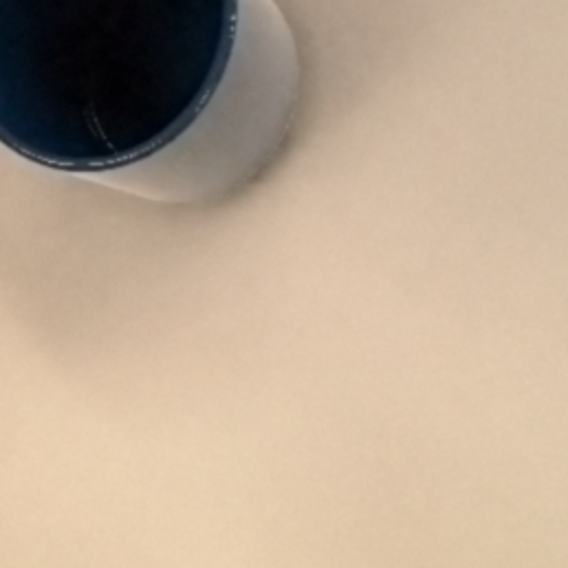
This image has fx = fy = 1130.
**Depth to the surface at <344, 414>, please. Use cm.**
37.7 cm

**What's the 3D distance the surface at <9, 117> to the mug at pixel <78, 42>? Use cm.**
7.5 cm

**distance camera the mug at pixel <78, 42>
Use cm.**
38.1 cm

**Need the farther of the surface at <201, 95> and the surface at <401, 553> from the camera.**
The surface at <401, 553>

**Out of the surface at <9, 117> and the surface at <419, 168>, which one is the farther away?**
The surface at <419, 168>

